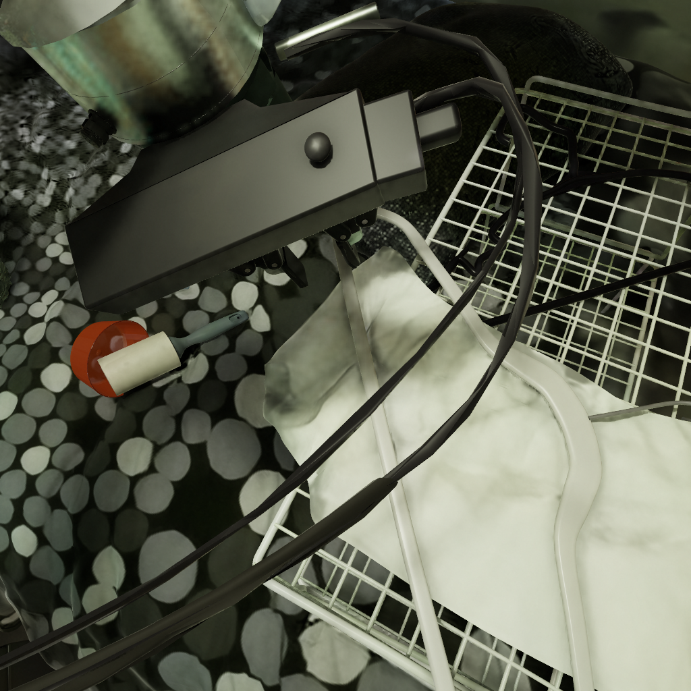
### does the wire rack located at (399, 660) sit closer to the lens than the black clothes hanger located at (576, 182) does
Yes.

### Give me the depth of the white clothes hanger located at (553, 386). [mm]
The white clothes hanger located at (553, 386) sits 319 millimeters from the camera.

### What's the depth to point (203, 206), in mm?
Point (203, 206) has a depth from the camera of 172 millimeters.

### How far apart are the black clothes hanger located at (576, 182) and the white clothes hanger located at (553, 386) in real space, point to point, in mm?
The actual distance between the black clothes hanger located at (576, 182) and the white clothes hanger located at (553, 386) is close to 225 millimeters.

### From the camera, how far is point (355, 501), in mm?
The depth at point (355, 501) is 138 millimeters.

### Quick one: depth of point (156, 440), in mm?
The camera is separated from point (156, 440) by 670 millimeters.

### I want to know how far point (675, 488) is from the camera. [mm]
Looking through the camera, point (675, 488) is about 293 millimeters away.

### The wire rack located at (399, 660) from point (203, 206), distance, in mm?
The Euclidean distance from the wire rack located at (399, 660) to point (203, 206) measures 258 millimeters.

